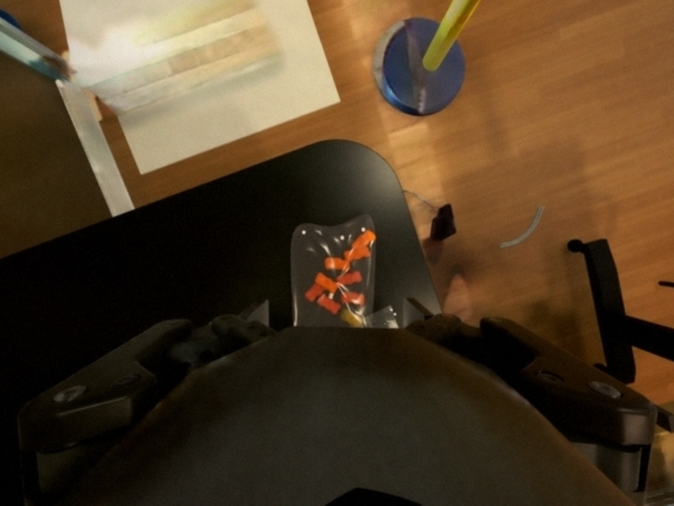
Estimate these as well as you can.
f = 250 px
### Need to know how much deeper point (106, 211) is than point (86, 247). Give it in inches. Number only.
22.9

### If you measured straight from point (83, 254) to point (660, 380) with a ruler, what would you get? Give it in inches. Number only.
73.7

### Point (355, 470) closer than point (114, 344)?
yes

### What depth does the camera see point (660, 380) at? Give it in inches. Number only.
41.1

